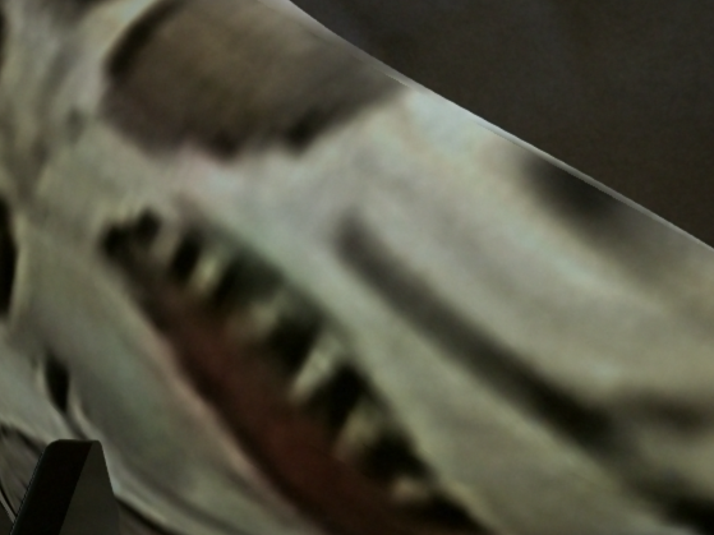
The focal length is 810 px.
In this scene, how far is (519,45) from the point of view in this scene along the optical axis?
0.388m

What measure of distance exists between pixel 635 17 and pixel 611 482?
1.006ft

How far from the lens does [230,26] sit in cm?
13.4

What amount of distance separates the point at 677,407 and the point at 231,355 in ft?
0.224

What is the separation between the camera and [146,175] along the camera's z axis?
0.442 ft

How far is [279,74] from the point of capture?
0.411 ft

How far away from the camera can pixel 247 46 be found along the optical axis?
130 millimetres

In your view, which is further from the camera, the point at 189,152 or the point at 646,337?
the point at 189,152

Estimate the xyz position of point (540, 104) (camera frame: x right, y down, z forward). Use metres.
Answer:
(0.092, -0.082, 0.405)

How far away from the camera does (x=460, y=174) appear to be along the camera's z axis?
0.343ft

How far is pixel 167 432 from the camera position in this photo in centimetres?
14.3

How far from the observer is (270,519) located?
139 millimetres

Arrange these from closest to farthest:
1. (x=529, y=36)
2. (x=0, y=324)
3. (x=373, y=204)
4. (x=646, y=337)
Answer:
(x=646, y=337)
(x=373, y=204)
(x=0, y=324)
(x=529, y=36)

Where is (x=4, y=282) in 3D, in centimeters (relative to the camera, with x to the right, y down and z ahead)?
(-7.1, 0.3, 16.4)

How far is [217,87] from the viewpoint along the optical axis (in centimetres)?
13.0

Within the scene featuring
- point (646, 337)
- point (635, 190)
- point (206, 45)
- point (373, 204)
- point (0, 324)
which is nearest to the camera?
point (646, 337)

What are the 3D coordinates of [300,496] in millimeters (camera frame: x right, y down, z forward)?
(-9, 37, 130)

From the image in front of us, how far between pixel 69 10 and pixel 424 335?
3.61 inches

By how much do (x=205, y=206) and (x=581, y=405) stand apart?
0.217 feet

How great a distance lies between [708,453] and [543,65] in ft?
1.080

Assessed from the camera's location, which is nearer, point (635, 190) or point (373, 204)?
point (373, 204)

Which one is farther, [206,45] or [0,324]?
[0,324]

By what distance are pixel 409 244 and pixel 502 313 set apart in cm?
1.6
